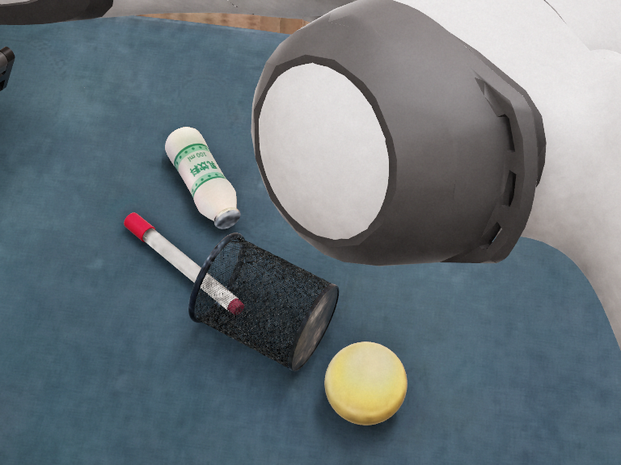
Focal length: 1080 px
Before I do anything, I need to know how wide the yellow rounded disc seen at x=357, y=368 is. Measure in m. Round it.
0.06 m
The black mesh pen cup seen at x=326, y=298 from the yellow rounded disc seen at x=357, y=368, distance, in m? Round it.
0.07 m
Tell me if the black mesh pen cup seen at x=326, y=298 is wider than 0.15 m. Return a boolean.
false
